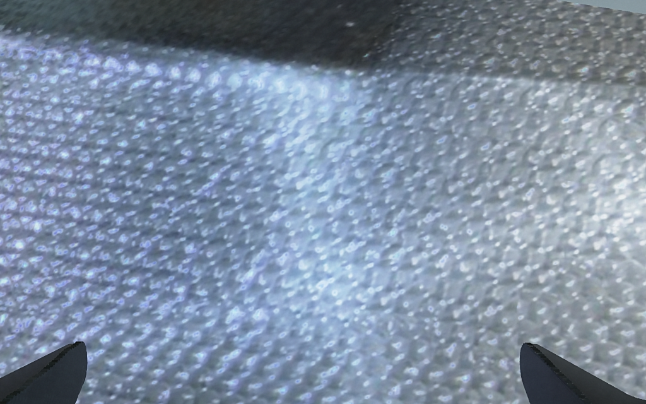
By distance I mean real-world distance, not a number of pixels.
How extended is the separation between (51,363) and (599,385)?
88mm

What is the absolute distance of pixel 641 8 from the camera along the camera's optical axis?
1.193 meters

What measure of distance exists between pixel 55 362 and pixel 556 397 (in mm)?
82

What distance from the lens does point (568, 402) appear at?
0.106 m

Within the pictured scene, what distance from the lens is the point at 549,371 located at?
0.377 feet

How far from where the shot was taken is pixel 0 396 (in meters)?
0.102

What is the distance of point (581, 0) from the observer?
120.7 cm

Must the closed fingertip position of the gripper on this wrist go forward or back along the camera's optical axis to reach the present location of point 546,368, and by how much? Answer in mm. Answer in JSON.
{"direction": "back", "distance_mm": 21}

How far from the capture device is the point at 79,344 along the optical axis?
0.128 meters

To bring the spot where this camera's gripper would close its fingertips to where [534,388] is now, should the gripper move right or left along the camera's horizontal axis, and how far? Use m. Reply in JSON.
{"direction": "right", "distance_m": 0.041}

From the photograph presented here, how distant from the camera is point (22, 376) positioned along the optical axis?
0.363 feet

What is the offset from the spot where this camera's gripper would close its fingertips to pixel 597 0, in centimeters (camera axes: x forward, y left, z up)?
(106.8, -47.6, 37.4)

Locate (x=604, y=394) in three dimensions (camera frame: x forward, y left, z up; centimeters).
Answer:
(10.3, -4.1, -2.8)

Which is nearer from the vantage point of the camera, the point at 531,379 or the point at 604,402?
the point at 604,402

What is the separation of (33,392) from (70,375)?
0.052ft

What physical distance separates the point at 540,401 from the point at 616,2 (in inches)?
48.65

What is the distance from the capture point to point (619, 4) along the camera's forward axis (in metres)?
1.199

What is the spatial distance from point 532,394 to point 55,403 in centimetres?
8.2

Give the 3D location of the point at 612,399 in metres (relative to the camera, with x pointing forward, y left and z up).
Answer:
(0.101, -0.042, -0.028)

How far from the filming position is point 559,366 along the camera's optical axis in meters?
0.116

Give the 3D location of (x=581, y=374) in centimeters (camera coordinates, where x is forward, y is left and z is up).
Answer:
(11.2, -4.1, -2.7)

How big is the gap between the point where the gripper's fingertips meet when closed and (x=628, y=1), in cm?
124.3
